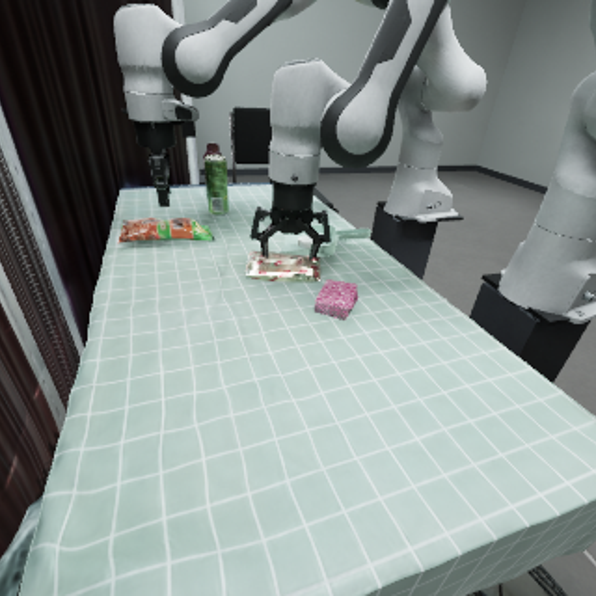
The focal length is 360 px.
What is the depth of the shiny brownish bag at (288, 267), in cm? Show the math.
Physical span: about 14.1 cm
Edge pixels: (247, 264), (320, 271)
Span in the image = sqrt((320 - 247)^2 + (271 - 264)^2) = 73 px
Depth = focal length * physical span / span in the image = 360 * 14.1 / 73 = 69.5 cm
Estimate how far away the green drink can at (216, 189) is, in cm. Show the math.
Physical span: about 15.4 cm
Edge pixels: (215, 154), (218, 215)
Span in the image = sqrt((218 - 215)^2 + (215 - 154)^2) = 61 px
Depth = focal length * physical span / span in the image = 360 * 15.4 / 61 = 90.9 cm
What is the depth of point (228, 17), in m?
0.568
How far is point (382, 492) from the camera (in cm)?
34.8
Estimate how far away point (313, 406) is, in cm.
43.3
